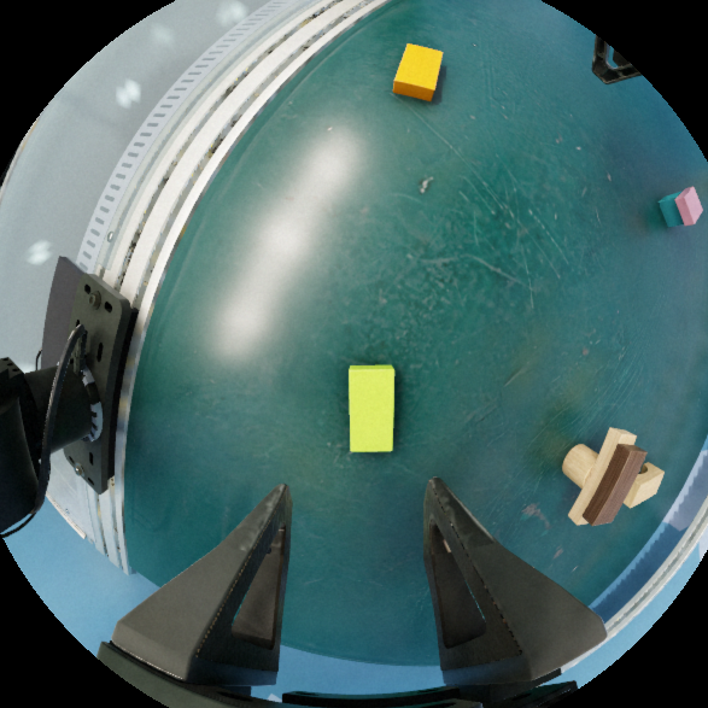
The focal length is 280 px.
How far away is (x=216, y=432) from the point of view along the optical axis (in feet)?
0.552

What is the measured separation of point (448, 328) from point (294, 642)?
41.7cm

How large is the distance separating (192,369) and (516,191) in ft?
0.819

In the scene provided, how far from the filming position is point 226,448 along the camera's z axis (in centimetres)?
17.0

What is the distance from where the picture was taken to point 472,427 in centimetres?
16.2

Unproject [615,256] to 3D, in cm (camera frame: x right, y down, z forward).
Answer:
(21.2, -8.0, 14.1)

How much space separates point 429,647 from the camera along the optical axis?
208 mm

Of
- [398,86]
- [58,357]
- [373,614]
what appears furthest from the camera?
[373,614]

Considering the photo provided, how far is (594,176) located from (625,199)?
0.045 metres

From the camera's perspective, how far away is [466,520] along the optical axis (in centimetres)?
6.3

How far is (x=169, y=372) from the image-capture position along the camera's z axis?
0.537 ft

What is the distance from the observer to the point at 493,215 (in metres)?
0.144

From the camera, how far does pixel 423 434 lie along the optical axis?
16.4 cm

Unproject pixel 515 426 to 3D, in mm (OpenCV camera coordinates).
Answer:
(110, 49, 161)

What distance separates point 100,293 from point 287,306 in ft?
0.482

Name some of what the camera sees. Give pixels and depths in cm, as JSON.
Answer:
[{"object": "green block", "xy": [363, 384], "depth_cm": 14.6}, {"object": "natural wood cylinder block", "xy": [572, 464], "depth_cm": 15.2}, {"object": "orange wood block", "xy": [410, 80], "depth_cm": 11.7}, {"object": "dark brown wood block", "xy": [615, 480], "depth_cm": 10.6}]

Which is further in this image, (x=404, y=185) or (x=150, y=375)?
(x=150, y=375)

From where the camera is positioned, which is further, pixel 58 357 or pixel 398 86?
pixel 58 357
